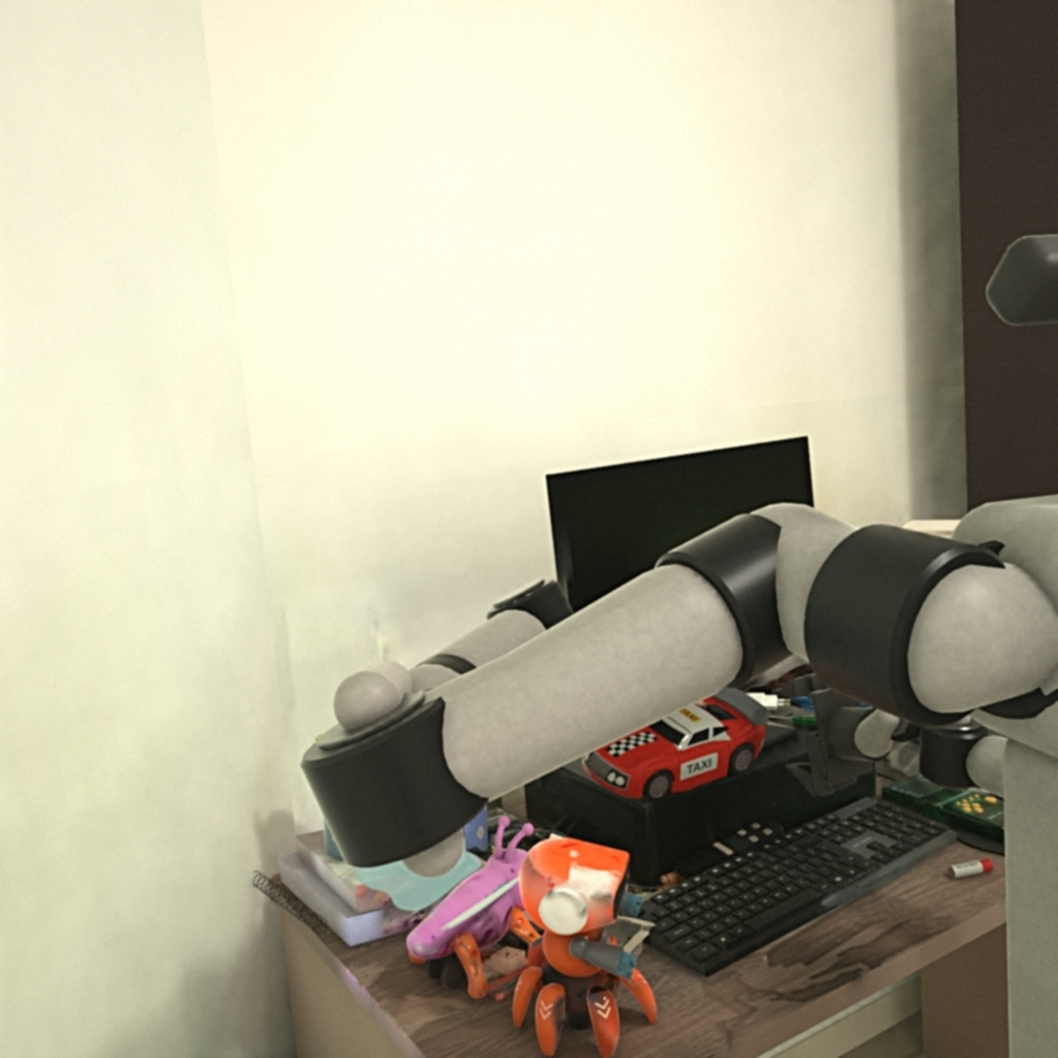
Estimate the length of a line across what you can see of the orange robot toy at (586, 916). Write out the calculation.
Physical span ≈ 17.2 cm
Endpoints: (583, 1029), (589, 843)
Span in pixels = √((589 − 583)² + (1029 − 843)²) = 186 px
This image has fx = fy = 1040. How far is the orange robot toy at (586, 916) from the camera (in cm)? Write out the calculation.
Depth = focal length × physical span ÷ span in pixels = 1040 × 17.2 ÷ 186 = 96.2 cm
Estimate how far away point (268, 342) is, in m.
1.333
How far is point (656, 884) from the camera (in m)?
1.185
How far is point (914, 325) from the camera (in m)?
1.991
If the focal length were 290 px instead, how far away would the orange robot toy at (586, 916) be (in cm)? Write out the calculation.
Depth = focal length × physical span ÷ span in pixels = 290 × 17.2 ÷ 186 = 26.8 cm
